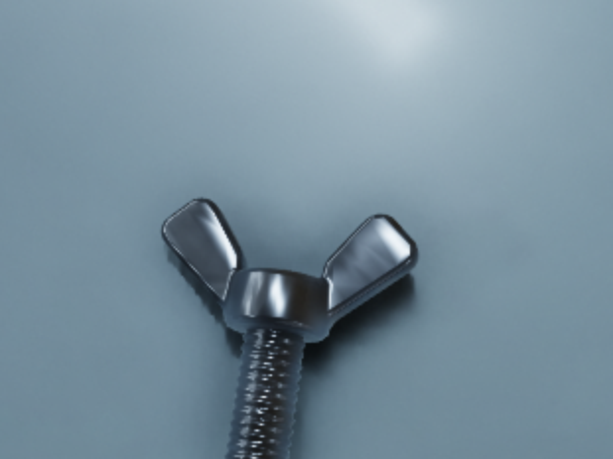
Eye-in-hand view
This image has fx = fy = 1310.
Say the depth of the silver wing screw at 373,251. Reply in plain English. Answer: About 12.1 cm from the camera.
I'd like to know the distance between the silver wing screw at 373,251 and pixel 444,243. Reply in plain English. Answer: ~1.1 cm
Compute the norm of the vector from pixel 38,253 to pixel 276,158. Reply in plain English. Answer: About 2.5 cm, straight-line.
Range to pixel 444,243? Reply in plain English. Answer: 12.9 cm.
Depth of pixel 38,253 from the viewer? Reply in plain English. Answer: Approximately 12.8 cm.
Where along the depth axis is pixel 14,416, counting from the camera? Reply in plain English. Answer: 12.6 cm.
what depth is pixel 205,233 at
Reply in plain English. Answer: That's 12.4 cm.
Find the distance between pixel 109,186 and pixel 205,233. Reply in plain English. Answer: Somewhere around 1.2 cm.
